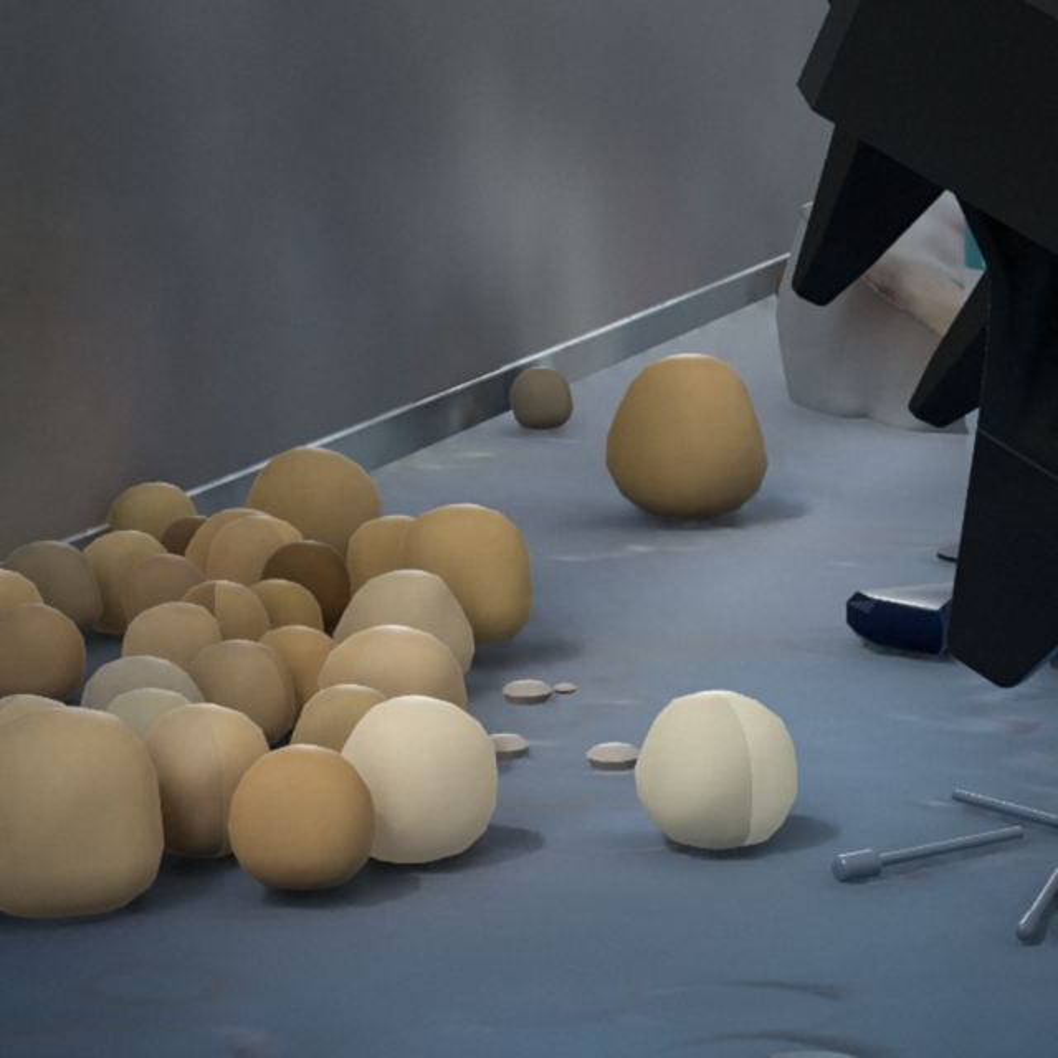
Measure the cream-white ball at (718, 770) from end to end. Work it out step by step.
Real span: about 3.2 cm
Edges: (634, 770), (796, 770)
Span in the image = 796 - 634 = 162 px
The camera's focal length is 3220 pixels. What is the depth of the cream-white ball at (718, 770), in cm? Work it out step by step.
Depth = focal length * real span / span in the image = 3220 * 3.2 / 162 = 63.6 cm
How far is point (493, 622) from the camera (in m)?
0.79
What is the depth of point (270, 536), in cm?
84.9
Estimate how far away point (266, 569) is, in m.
0.82
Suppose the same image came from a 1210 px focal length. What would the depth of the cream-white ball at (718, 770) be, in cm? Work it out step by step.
Depth = focal length * real span / span in the image = 1210 * 3.2 / 162 = 23.9 cm
